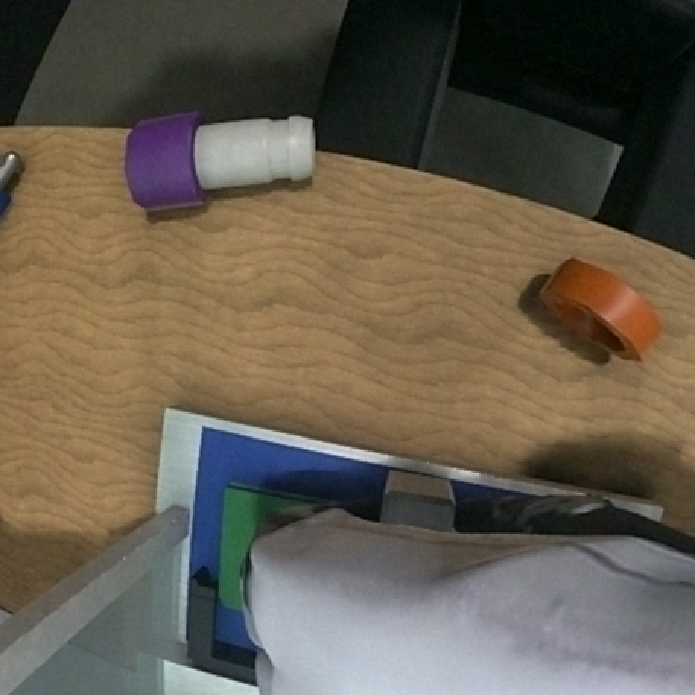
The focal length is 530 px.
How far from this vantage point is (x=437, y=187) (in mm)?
197

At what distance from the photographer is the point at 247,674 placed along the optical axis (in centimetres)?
18.1

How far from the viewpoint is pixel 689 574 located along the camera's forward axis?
0.176 feet

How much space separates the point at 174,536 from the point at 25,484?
10.2cm

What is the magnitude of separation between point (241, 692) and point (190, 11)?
125.3 centimetres

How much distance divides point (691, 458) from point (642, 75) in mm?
368

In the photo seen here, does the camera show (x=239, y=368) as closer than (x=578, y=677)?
No

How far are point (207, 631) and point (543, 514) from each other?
5.60 inches

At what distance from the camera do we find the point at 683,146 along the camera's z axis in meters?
0.34

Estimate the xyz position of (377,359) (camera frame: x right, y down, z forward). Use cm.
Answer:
(1.1, 0.5, 20.0)

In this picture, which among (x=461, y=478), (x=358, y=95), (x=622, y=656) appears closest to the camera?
(x=622, y=656)

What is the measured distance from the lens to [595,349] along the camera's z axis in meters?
0.19

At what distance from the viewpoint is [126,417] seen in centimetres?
21.3

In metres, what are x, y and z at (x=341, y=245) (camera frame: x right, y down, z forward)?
(-0.003, -0.039, 0.202)

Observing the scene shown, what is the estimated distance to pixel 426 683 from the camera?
59 mm

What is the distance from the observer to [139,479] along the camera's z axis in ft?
0.70

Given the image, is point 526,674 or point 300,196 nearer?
point 526,674

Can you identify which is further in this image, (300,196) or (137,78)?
(137,78)

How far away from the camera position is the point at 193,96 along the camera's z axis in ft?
3.25

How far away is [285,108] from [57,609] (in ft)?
3.31

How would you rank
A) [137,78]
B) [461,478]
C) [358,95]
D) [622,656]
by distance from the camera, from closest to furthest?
[622,656]
[461,478]
[358,95]
[137,78]

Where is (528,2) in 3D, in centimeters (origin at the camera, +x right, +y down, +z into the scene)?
(13.4, -28.8, 35.4)

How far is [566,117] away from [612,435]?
430mm
